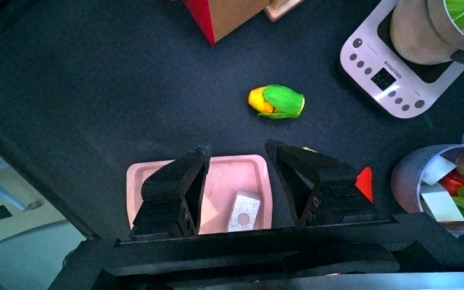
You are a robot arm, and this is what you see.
Among the toy corn cob seen at (293, 101) and the white kitchen appliance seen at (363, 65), the end effector's fingertips are closer to the toy corn cob.
Relative to the gripper, the surface at (442, 79) is on the right.
With respect to the gripper tips, the lateral displacement of the surface at (38, 114) is 30.7 centimetres left.
From the end effector fingertips to the surface at (228, 21) it is 17.1 centimetres.
Along the gripper's pointing direction, the surface at (442, 79) lies ahead of the fingertips by 8.0 centimetres.
To be level with the surface at (38, 114), the gripper must still advance 11.2 centimetres.
